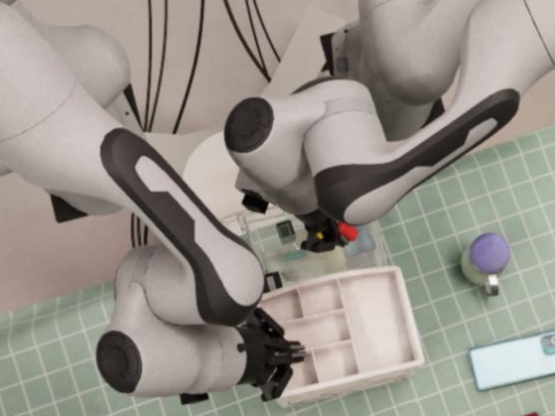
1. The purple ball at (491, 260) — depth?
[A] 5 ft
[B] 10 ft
A
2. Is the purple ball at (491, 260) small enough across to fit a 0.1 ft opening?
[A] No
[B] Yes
A
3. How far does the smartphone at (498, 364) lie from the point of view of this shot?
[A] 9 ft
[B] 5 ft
B
